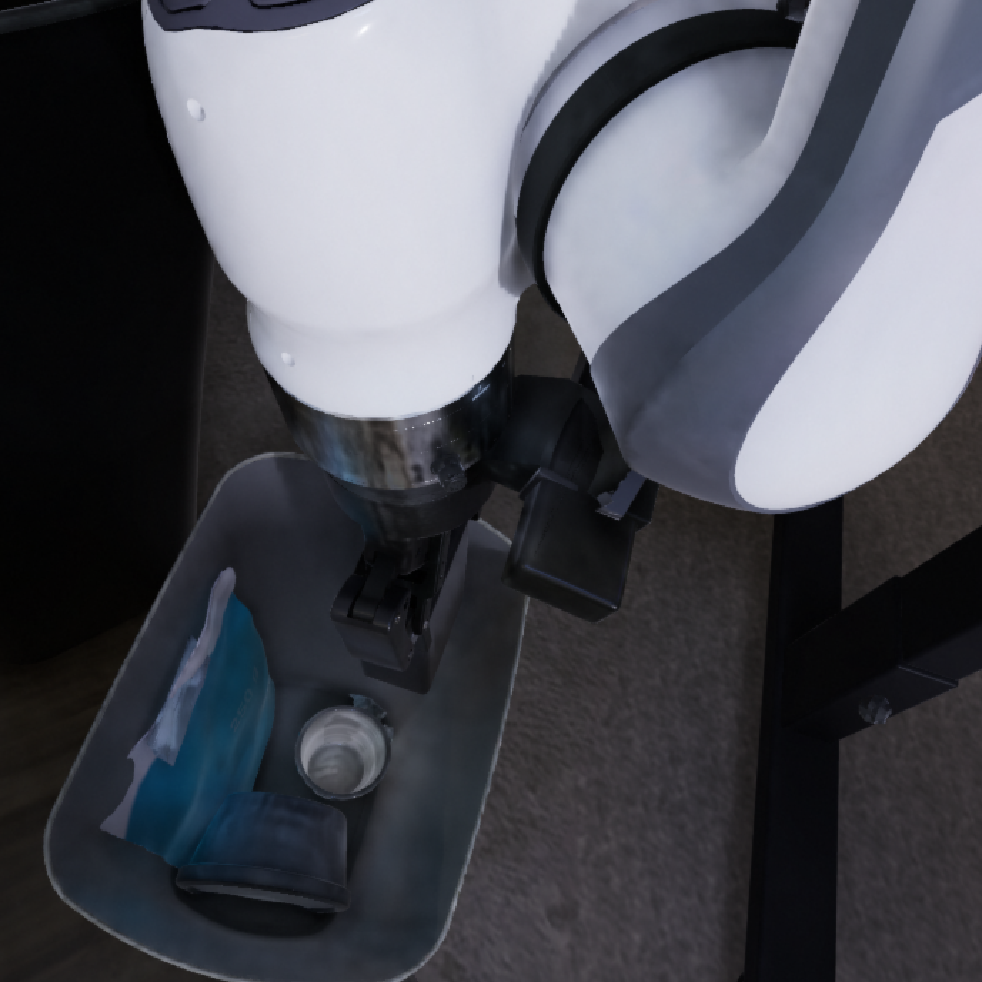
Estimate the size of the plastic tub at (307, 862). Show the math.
Actual span ≈ 10.3 cm
Edges: (202, 838), (346, 861)
Span in pixels = sqrt((346 - 202)^2 + (861 - 838)^2) = 146 px
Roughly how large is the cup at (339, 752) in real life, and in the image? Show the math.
Actual span ≈ 7.2 cm
Edges: (295, 752), (390, 752)
Span in pixels = 390 - 295 = 95 px
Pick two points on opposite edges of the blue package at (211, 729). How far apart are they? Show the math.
Actual span ≈ 16.2 cm
Edges: (151, 851), (259, 633)
Span in pixels = sqrt((259 - 151)^2 + (851 - 633)^2) = 243 px
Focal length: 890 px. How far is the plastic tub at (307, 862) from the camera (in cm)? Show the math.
Distance from the camera = focal length * actual span / span in pixels = 890 * 10.3 / 146 = 62.8 cm
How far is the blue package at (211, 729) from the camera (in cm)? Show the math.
Distance from the camera = focal length * actual span / span in pixels = 890 * 16.2 / 243 = 59.3 cm
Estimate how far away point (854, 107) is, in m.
0.15
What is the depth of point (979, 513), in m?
1.14
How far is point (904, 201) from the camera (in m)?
0.16
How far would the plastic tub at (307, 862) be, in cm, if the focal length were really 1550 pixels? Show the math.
Distance from the camera = focal length * actual span / span in pixels = 1550 * 10.3 / 146 = 109.3 cm
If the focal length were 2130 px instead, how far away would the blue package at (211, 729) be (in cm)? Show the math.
Distance from the camera = focal length * actual span / span in pixels = 2130 * 16.2 / 243 = 142.0 cm
